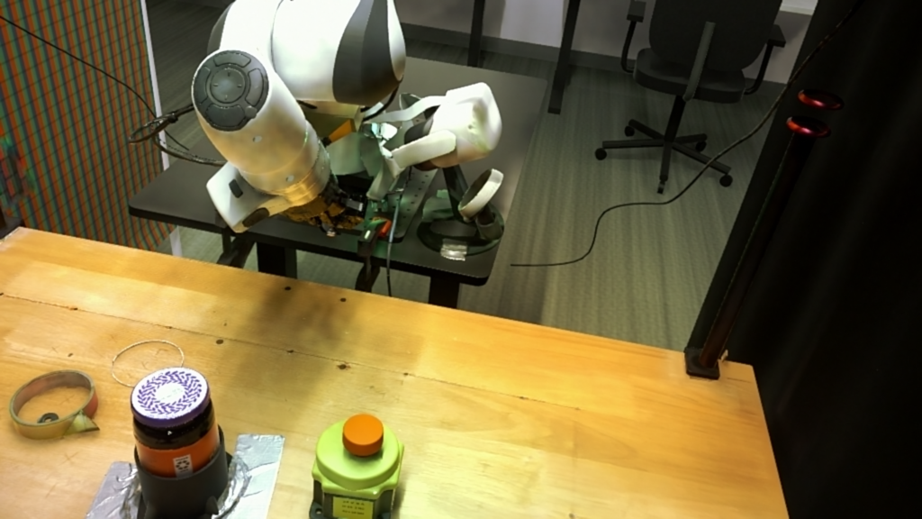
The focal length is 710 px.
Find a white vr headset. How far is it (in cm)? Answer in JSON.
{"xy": [472, 115], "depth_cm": 103.0}
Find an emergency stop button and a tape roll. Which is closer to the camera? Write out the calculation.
Emergency stop button: at (365, 481), depth: about 66.2 cm
Tape roll: at (69, 377), depth: about 79.0 cm
Comparison: 66.2 < 79.0
Answer: emergency stop button
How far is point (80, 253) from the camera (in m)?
1.00
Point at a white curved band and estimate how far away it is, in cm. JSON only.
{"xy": [494, 177], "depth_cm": 106.6}
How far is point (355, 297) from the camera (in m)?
0.98
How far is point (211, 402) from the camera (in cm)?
65.2
